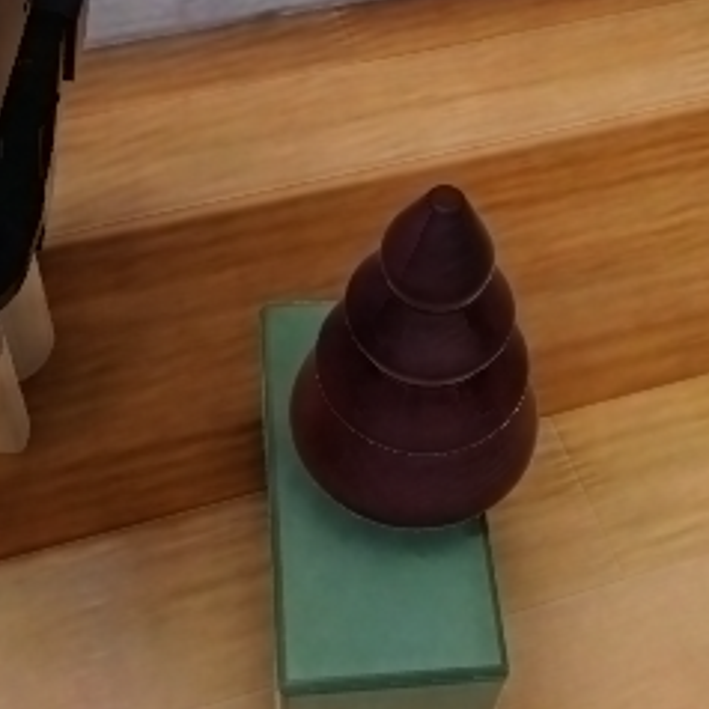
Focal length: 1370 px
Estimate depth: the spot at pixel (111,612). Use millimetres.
211mm
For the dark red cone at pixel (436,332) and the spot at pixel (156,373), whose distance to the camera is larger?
The spot at pixel (156,373)
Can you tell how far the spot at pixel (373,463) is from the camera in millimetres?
174mm
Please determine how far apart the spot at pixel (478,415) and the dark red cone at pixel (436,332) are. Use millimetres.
15mm
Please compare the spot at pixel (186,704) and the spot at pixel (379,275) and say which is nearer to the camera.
The spot at pixel (379,275)
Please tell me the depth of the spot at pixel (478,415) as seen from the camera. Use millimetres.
169mm
